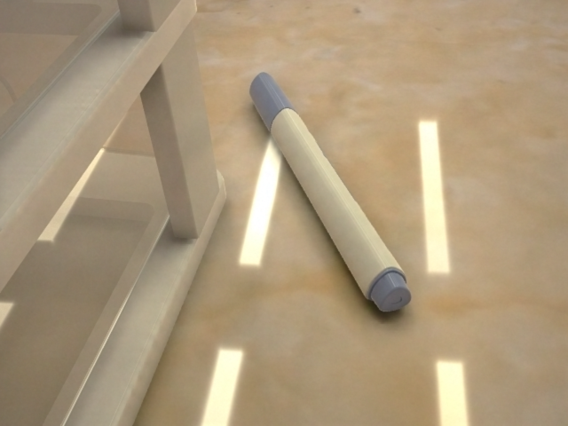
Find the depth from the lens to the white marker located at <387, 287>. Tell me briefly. About 16.8 cm.
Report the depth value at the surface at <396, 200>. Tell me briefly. Roughly 21.0 cm.
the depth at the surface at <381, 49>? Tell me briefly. Its depth is about 29.0 cm.
